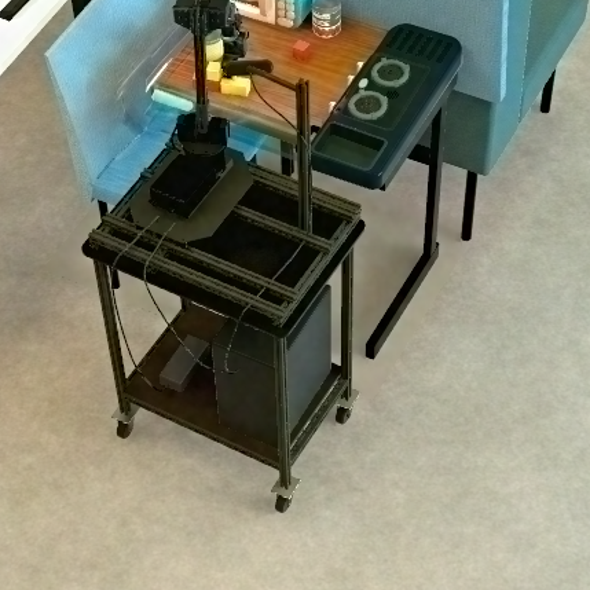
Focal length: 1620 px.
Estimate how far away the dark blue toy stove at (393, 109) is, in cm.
365.0
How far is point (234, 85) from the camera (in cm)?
356.9
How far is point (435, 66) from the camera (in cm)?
354.3
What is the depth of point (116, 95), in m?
3.786
